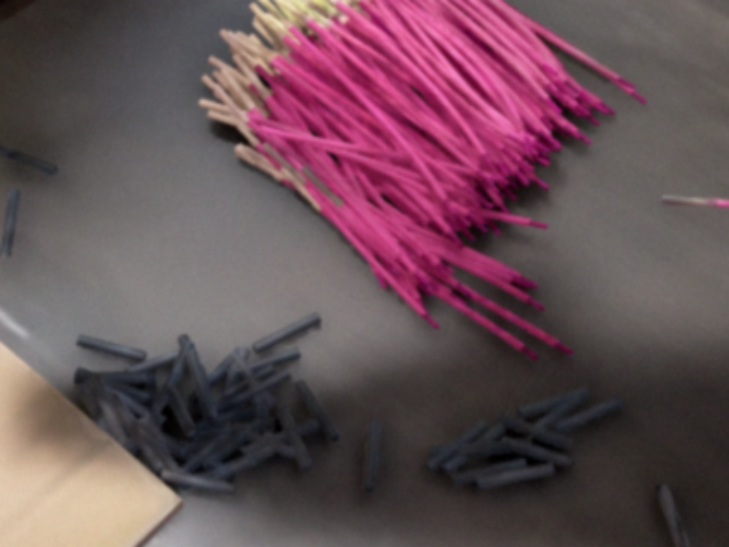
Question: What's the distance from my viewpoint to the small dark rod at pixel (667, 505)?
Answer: 0.664 m

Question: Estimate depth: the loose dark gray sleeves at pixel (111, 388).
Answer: 0.687 m

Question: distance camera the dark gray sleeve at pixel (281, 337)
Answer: 0.697 m

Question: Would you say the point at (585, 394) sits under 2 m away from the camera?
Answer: yes

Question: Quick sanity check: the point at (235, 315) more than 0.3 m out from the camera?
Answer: yes

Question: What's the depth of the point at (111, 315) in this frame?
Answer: 0.707 m

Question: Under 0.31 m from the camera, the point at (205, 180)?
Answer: no

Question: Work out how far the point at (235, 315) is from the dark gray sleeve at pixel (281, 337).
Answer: 0.017 m

